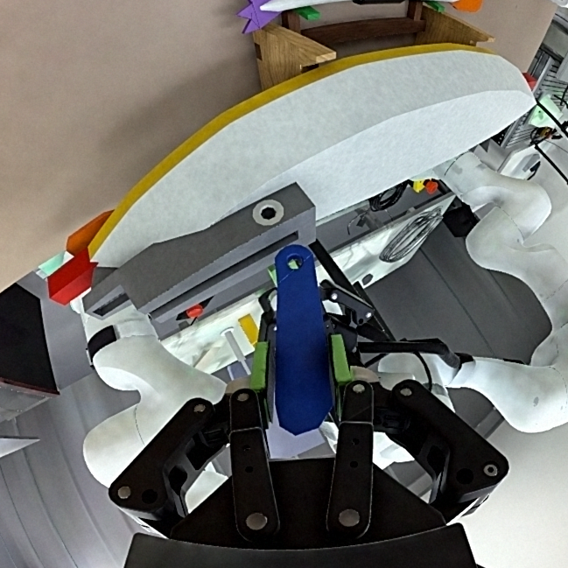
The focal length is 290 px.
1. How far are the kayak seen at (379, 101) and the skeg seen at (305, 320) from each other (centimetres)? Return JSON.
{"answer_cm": 15.4}
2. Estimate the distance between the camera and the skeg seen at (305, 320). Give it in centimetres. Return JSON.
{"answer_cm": 16.5}
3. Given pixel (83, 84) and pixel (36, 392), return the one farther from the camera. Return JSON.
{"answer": "pixel (36, 392)"}
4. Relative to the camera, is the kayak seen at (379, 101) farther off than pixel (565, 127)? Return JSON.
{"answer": false}
